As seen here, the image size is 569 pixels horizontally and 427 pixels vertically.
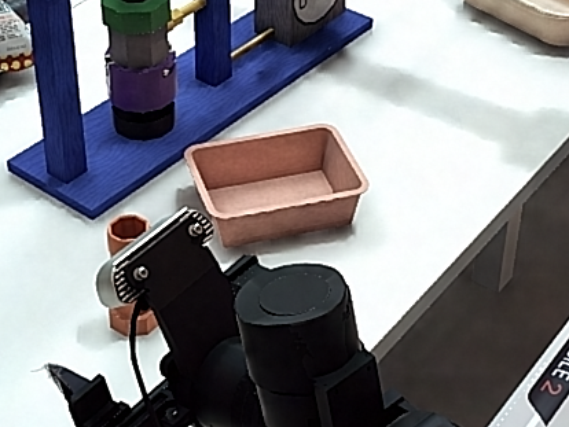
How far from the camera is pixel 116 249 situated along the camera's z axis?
95.2cm

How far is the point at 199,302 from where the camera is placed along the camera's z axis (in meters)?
0.732

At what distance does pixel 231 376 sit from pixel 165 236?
0.087 m

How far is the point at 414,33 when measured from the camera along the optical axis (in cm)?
135.5

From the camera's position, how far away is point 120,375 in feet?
3.186

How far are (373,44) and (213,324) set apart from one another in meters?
0.659

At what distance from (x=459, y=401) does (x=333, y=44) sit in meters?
0.817

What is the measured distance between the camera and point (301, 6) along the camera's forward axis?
128.7cm

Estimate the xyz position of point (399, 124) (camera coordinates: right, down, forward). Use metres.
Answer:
(0.111, -0.087, 1.226)

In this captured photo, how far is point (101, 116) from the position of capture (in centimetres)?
120.7

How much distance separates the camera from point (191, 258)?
0.730 metres

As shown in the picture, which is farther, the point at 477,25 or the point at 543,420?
the point at 477,25

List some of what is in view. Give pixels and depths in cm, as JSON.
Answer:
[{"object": "tray", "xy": [272, 197], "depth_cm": 113.5}]

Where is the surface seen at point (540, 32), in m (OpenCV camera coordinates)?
(0.268, -0.190, 1.327)

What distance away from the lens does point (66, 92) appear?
1072mm

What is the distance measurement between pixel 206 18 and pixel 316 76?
14.7 cm
